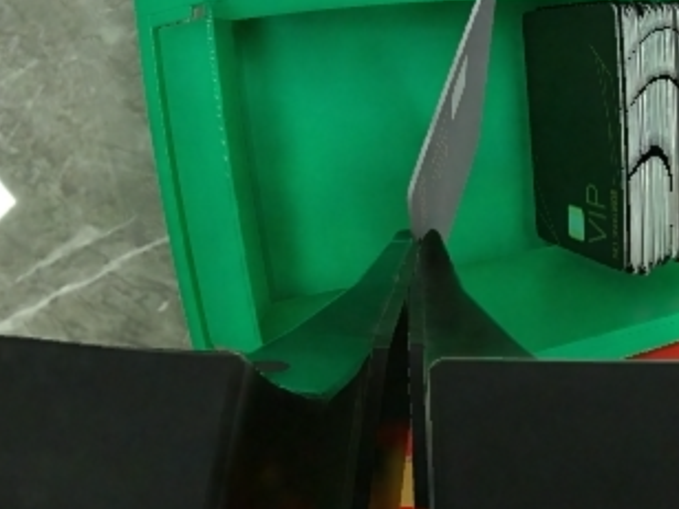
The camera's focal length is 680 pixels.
How far is point [349, 16] from point [283, 313] (cm)? A rough figure will do.
=> Approx. 10 cm.
Which is the more distant of point [640, 437] and point [263, 305]?
=> Point [263, 305].
Of the two, point [417, 503] and point [153, 25], which one is farther back?
=> Point [153, 25].
